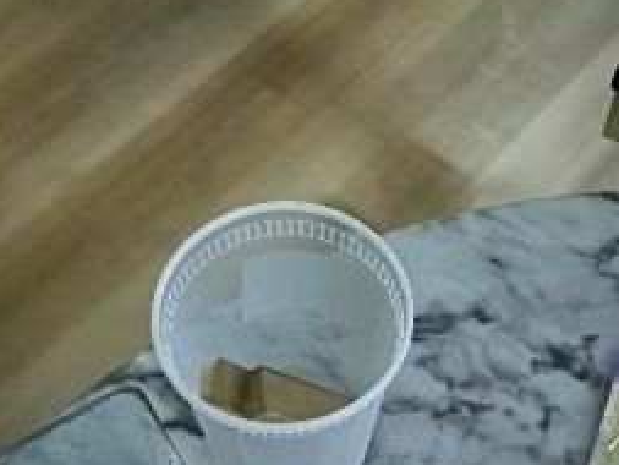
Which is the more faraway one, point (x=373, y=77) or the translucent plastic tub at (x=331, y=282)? point (x=373, y=77)
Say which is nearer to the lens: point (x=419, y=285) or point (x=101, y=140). point (x=419, y=285)
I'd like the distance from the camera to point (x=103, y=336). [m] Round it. 1.5
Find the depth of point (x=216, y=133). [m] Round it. 1.7
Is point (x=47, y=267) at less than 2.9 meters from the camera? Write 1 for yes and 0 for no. 1
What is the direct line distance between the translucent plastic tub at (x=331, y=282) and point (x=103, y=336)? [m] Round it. 1.0
